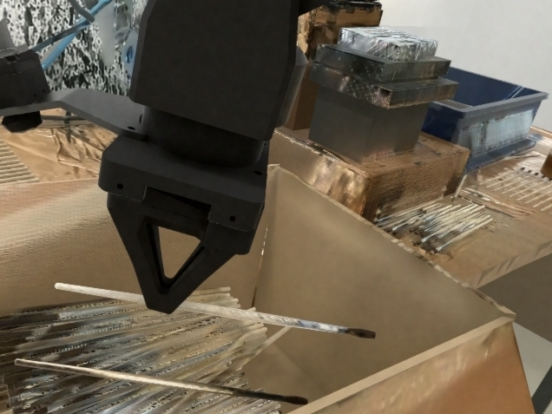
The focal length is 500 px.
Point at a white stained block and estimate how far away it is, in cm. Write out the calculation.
Pixel: (377, 40)
Edge pixels: (339, 31), (434, 55)
Size in pixels = √((434 − 339)² + (55 − 31)²) = 98 px
Physical size ≈ 12.7 cm
Distance = focal length × physical size ÷ size in pixels = 500 × 12.7 ÷ 98 = 64.8 cm
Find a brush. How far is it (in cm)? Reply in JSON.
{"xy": [182, 325], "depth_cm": 35.6}
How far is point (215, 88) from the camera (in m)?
0.184
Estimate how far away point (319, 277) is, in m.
0.370
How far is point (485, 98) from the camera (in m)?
1.127
